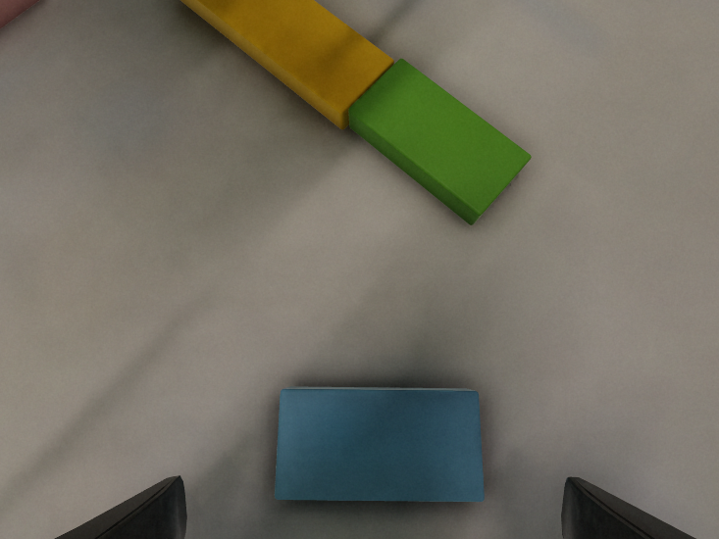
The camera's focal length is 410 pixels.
<question>What depth does the camera see the light blue block at (424, 427) at?
1. 7 centimetres
2. 13 centimetres</question>
<answer>2</answer>
<question>What depth does the camera see the point at (664, 110) at?
1. 63 centimetres
2. 16 centimetres
3. 124 centimetres
4. 32 centimetres</question>
<answer>2</answer>
<question>What depth does the camera see the green block at (434, 157) at?
1. 7 centimetres
2. 64 centimetres
3. 15 centimetres
4. 31 centimetres</question>
<answer>3</answer>
<question>What depth does the camera see the point at (385, 76) at?
1. 15 centimetres
2. 2 centimetres
3. 8 centimetres
4. 4 centimetres</question>
<answer>1</answer>
<question>What depth does the camera see the orange block at (306, 36) at?
1. 16 centimetres
2. 8 centimetres
3. 4 centimetres</question>
<answer>1</answer>
<question>What depth does the camera see the point at (334, 393) at?
1. 35 centimetres
2. 13 centimetres
3. 21 centimetres</question>
<answer>2</answer>
